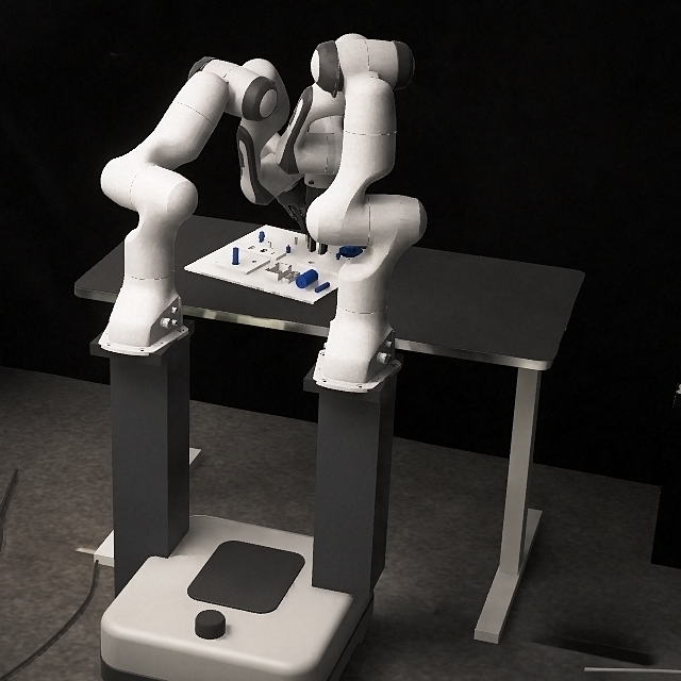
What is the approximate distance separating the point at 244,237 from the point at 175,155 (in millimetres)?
746

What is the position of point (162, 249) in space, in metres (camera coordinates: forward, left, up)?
(3.539, 0.394, 0.201)

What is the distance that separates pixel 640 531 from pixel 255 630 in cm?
136.9

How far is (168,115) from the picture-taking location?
3.524 meters

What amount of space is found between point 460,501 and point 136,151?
158.5 cm

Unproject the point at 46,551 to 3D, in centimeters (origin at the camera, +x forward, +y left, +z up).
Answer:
(424.6, 78.1, -56.1)

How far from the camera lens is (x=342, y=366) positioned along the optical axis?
3.417m

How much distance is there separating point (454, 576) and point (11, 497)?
4.170ft

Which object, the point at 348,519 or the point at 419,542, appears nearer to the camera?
the point at 348,519

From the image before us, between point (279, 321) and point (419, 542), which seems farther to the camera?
point (419, 542)

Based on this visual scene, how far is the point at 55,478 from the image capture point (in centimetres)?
460.4

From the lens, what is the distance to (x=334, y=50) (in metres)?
3.328

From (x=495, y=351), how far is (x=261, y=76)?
825mm

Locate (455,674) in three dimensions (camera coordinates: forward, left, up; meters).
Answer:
(3.827, -0.276, -0.798)

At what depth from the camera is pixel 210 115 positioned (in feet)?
11.576

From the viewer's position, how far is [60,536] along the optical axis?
431.6 centimetres

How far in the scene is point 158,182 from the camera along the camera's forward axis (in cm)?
345.0

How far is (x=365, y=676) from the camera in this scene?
380.5 centimetres

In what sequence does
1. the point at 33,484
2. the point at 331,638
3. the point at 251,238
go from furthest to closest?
the point at 33,484
the point at 251,238
the point at 331,638

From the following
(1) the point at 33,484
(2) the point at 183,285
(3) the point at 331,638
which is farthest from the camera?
(1) the point at 33,484

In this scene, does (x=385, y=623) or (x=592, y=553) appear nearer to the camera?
(x=385, y=623)

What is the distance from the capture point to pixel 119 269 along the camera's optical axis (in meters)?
4.032

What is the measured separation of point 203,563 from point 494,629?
29.23 inches
